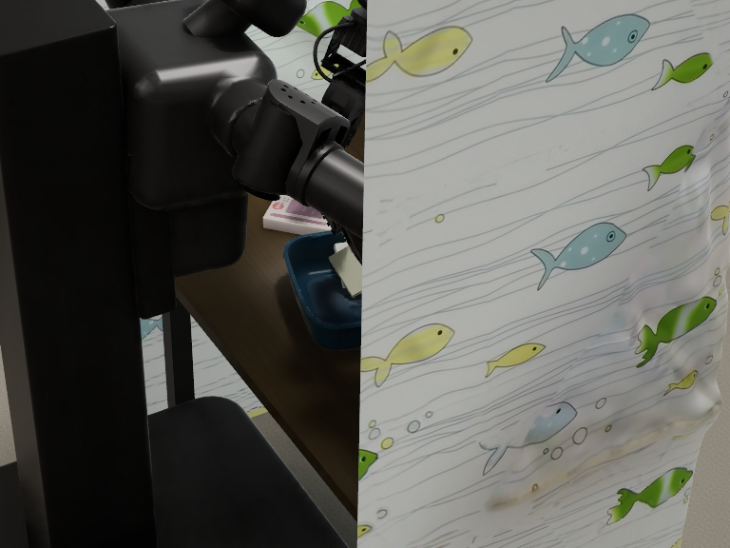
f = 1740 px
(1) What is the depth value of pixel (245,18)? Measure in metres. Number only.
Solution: 2.38
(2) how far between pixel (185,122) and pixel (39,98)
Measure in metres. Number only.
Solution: 0.20
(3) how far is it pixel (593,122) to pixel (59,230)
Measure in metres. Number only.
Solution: 0.77
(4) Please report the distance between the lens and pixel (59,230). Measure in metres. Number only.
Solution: 2.41
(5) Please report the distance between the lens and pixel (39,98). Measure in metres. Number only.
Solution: 2.28
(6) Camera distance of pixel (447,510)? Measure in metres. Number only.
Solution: 2.40
